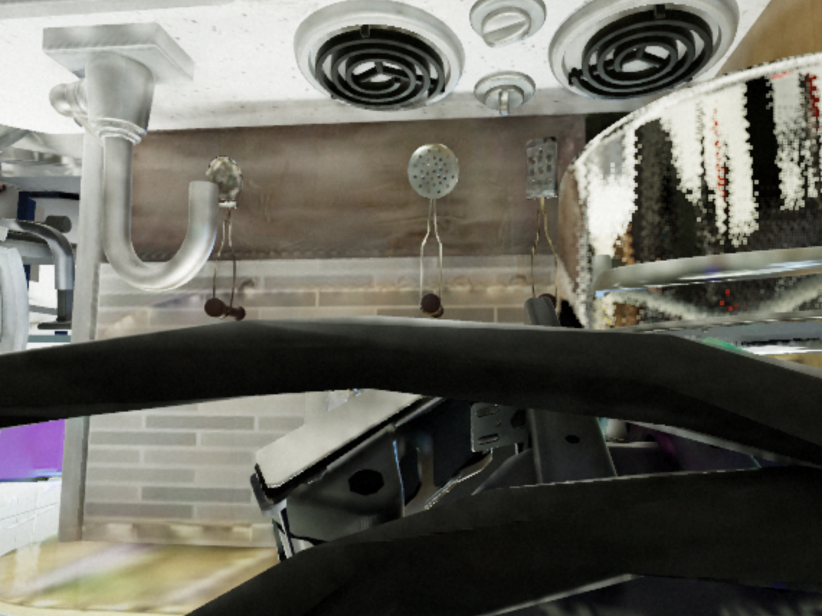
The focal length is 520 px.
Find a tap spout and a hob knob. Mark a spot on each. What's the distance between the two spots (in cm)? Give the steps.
Tap spout: pixel (189, 262), depth ≈ 37.2 cm
Hob knob: pixel (511, 23), depth ≈ 36.5 cm
Difference across the image ≈ 28.2 cm
Depth difference = 37.2 - 36.5 = 0.7 cm
Total distance = sqrt(difference across the image^2 + depth difference^2) = sqrt(28.2^2 + 0.7^2) = 28.2 cm
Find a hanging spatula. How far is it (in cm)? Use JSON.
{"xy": [534, 169], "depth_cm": 44.9}
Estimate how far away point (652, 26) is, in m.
0.363
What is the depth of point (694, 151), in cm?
11.7
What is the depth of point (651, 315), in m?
0.119
